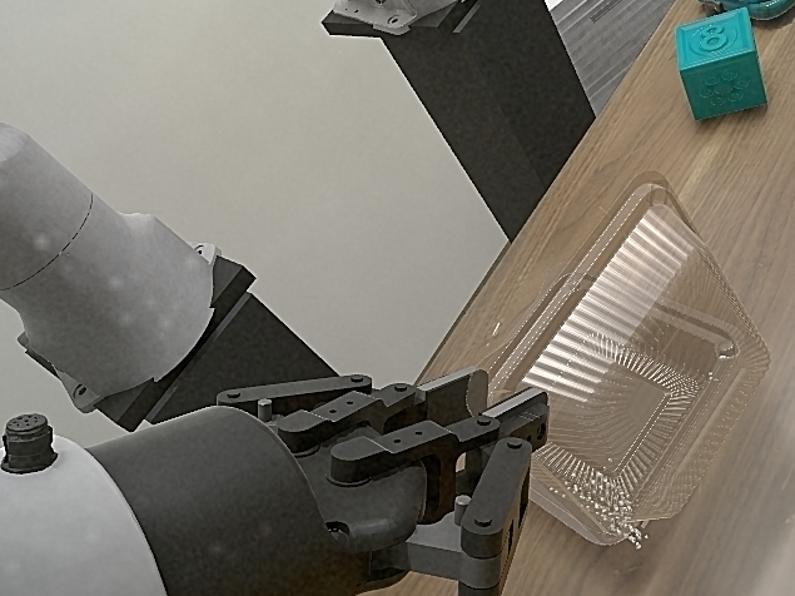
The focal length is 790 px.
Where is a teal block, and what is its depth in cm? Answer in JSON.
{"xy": [721, 48], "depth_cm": 58.3}
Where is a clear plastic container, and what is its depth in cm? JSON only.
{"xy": [651, 316], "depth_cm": 33.6}
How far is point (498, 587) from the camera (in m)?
0.222
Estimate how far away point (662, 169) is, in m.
0.606
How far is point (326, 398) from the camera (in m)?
0.303
